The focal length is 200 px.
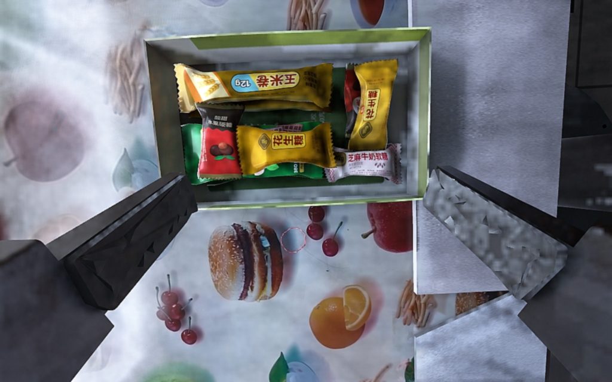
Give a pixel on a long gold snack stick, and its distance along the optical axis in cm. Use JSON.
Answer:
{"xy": [236, 82], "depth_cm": 16.7}

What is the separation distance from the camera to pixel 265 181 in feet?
0.71

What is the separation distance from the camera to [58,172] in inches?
8.59

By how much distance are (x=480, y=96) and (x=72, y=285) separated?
0.31 m

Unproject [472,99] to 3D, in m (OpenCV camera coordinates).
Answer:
(0.176, -0.097, 0.209)

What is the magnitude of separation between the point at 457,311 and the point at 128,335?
39.6 centimetres

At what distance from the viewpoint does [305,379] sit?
0.800 feet

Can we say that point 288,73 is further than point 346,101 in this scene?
No

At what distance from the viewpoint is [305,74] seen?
0.17 metres

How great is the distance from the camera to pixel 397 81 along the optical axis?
0.685 ft

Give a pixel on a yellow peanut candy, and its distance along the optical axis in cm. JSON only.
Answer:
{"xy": [372, 131], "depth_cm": 19.1}

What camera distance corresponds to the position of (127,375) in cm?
24.1

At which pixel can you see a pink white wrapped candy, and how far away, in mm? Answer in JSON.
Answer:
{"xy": [347, 166], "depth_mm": 182}

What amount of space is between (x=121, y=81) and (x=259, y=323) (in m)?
0.31

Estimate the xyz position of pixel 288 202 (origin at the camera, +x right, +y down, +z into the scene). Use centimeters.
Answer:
(-1.7, 1.2, 19.6)

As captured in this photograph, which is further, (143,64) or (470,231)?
(143,64)

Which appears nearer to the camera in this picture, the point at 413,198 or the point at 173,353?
the point at 413,198

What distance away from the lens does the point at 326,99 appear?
17.9 cm

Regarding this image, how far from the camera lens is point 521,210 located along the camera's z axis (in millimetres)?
44

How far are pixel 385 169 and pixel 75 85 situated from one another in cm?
33.3

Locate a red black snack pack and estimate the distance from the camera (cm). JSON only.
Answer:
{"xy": [220, 165], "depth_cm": 17.7}
